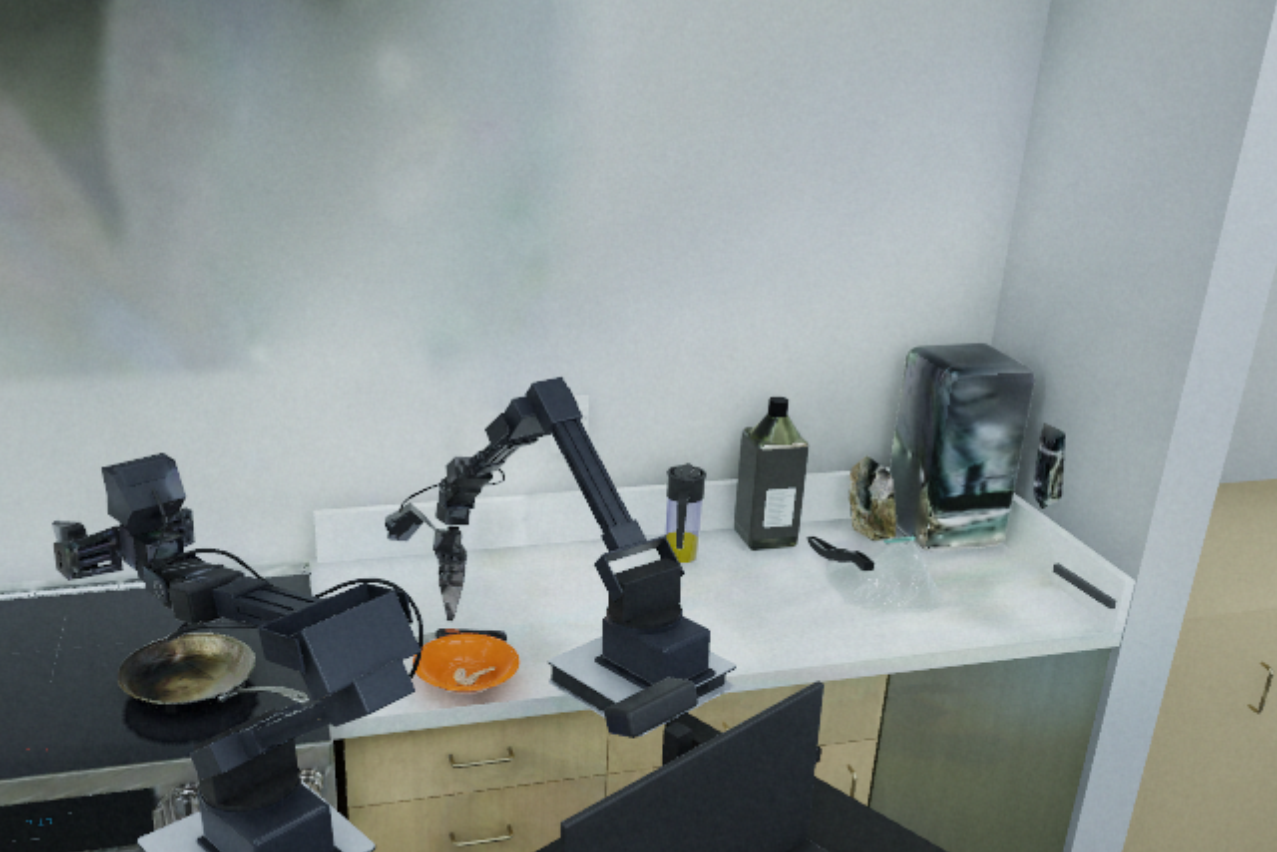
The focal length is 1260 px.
Q: Determine whether the dark bottle @ (779, 445) is wider than 0.095 m. Return a boolean.
A: True
Q: The pan @ (160, 681) and the dark bottle @ (779, 445): which one is nearer to the camera?
A: pan
Q: Measure longest side of the wooden drawer @ (533, 747). Answer in metres. Roughly is fine.
A: 0.4
Q: Camera distance of the orange bowl @ (437, 669), in metres? Roughly is fine.
A: 2.0
